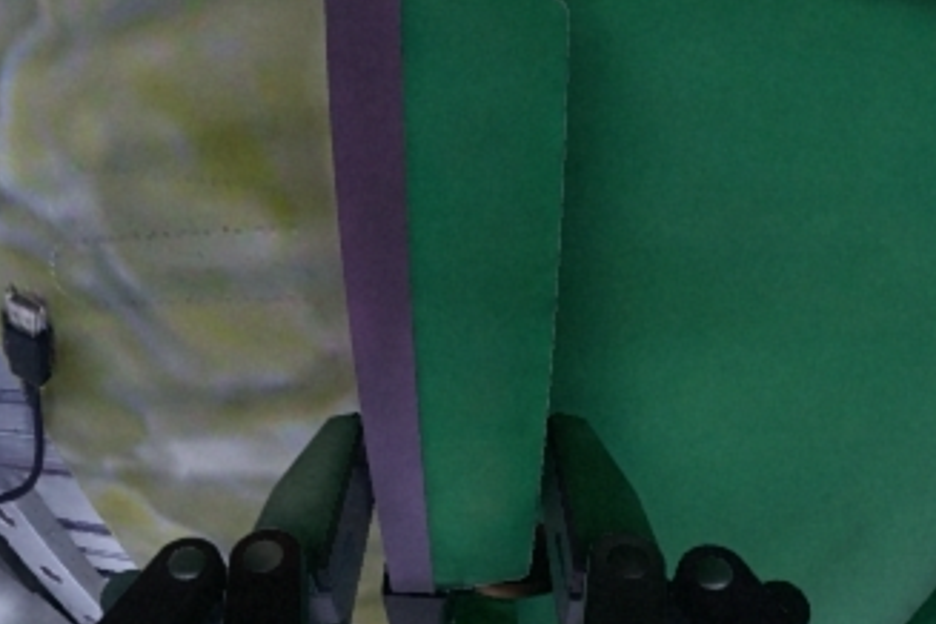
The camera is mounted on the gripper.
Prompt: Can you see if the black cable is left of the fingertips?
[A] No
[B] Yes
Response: B

